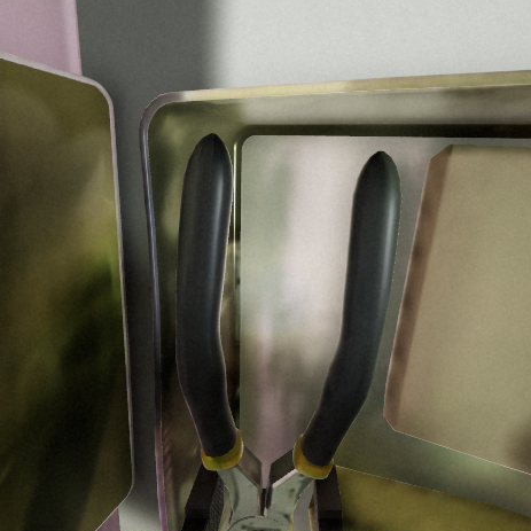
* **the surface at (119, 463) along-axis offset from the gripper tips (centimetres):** 5.7
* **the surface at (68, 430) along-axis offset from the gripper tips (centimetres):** 2.9
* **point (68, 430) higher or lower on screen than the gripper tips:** higher
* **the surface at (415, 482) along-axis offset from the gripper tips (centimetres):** 1.0
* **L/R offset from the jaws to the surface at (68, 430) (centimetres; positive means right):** -9.3
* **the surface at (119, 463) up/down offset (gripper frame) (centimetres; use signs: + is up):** -4.0
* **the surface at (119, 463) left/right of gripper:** left
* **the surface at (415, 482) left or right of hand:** right
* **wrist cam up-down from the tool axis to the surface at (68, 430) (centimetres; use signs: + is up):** 0.2
